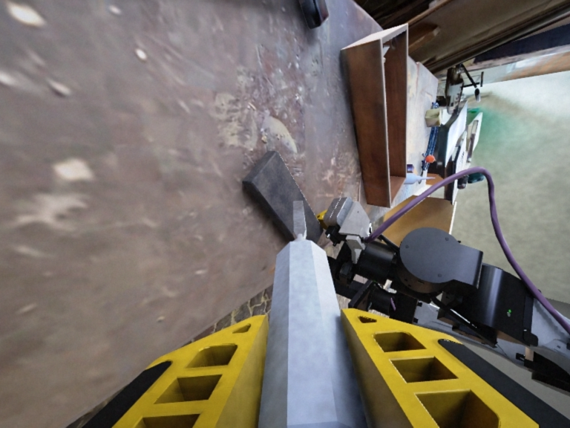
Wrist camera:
For this image, determine the depth of the chisel at pixel (304, 309). Use centimeters. roughly 8.3 cm
Say which is nearer to the lens: the hammer at pixel (311, 10) or the open wooden box at pixel (377, 83). the hammer
Where along the depth axis is the point at (274, 135), counting from the camera in centimeters? roughly 30.3 cm
how far is the open wooden box at pixel (377, 83) from the chisel at pixel (304, 309) in real life
Use centimeters. roughly 41.4 cm
How far back from the lens is the point at (135, 148) in centimeters? roughly 19.7 cm
what is distance of the point at (344, 126) to the camera
Use centimeters. roughly 42.7 cm
